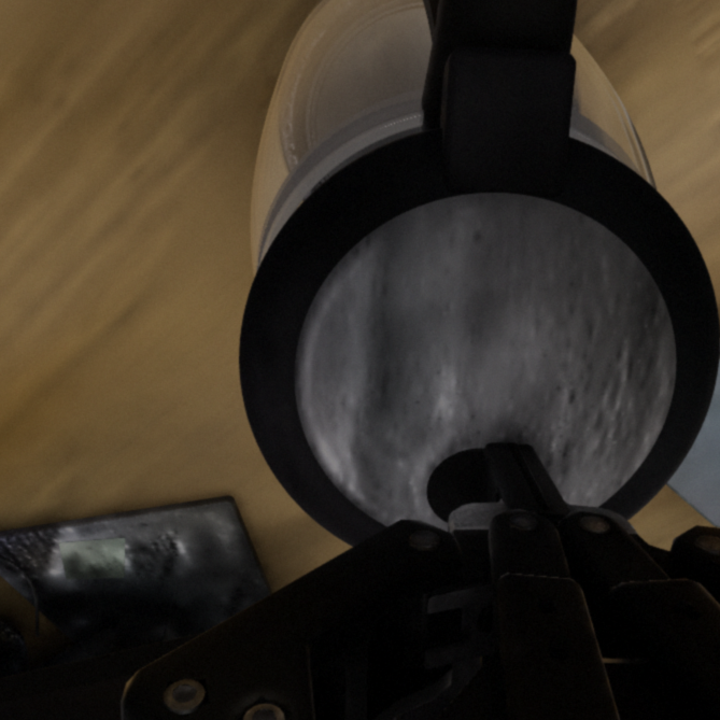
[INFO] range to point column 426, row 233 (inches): 6.0
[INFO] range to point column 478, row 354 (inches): 6.2
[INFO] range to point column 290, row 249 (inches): 6.4
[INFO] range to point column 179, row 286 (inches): 17.8
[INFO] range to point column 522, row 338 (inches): 6.1
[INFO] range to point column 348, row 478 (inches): 6.9
